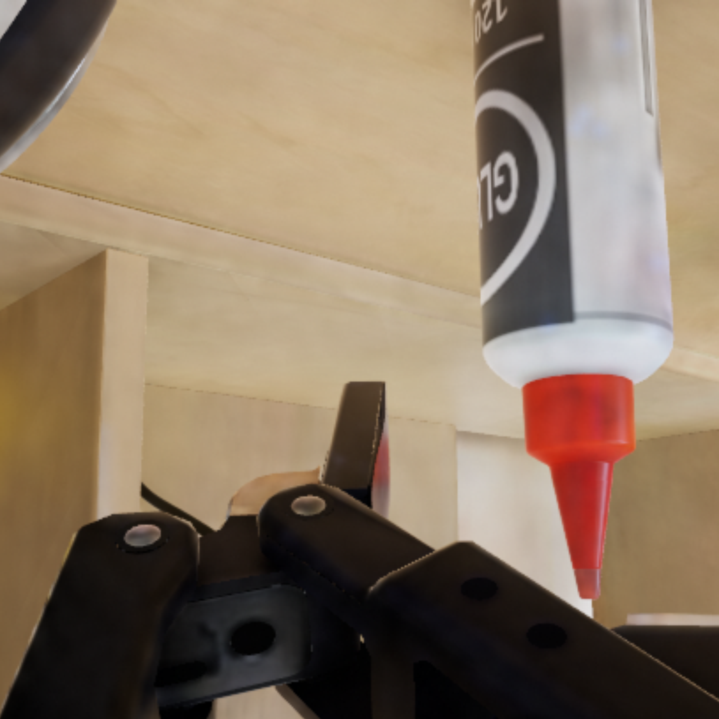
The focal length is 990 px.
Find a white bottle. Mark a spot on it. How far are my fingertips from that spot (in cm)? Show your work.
Where the fingertips would meet: pixel (642, 400), depth ≈ 17.1 cm
White bottle: pixel (539, 122), depth ≈ 20.9 cm
Forward = object depth − fingertip depth = 20.9 − 17.1 = 3.8 cm
Right of the fingertips ≈ -1.3 cm
Down from the fingertips ≈ -6.0 cm
Straight-line distance = √(forward² + right² + down²) = √(3.8² + (-1.3)² + (-6.0)²) = 7.2 cm
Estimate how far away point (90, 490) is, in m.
0.37
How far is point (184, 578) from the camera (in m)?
0.11
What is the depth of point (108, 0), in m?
0.13
